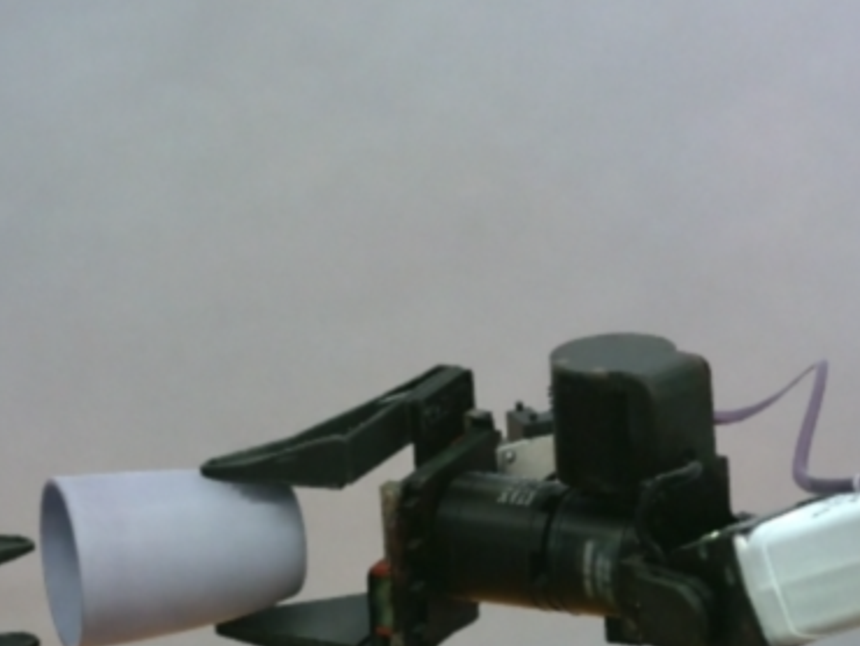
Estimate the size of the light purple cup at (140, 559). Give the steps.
Physical span: about 12.4 cm
Opposite edges: (41, 566), (306, 548)
Apparent span = sqrt((306 - 41)^2 + (566 - 548)^2) = 266 px
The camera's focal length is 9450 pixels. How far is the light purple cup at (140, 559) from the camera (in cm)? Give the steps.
Depth = focal length * physical span / apparent span = 9450 * 12.4 / 266 = 440.5 cm
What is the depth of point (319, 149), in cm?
463.8
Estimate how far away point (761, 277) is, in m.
4.743
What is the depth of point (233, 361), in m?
4.665
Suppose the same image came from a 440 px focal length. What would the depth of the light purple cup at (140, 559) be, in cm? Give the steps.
Depth = focal length * physical span / apparent span = 440 * 12.4 / 266 = 20.5 cm
